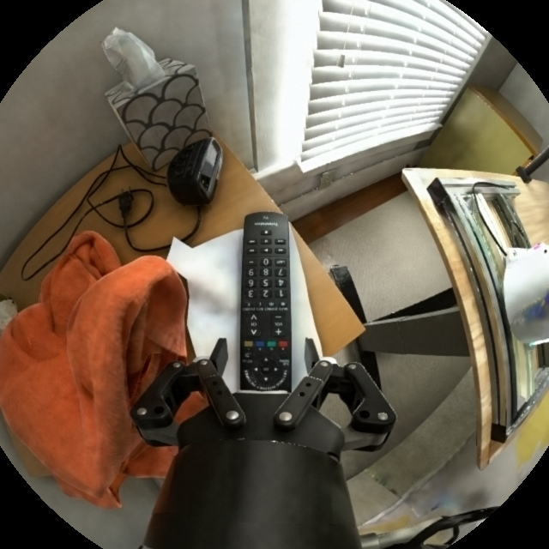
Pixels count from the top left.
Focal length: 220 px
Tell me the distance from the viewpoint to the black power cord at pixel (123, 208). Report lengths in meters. 0.254 m
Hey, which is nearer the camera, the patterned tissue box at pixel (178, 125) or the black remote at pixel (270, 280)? The black remote
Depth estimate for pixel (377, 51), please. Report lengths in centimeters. 28.6 cm
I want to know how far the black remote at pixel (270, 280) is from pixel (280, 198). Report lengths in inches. 28.4 in
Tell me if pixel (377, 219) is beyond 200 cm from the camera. No
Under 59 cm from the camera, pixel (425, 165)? No
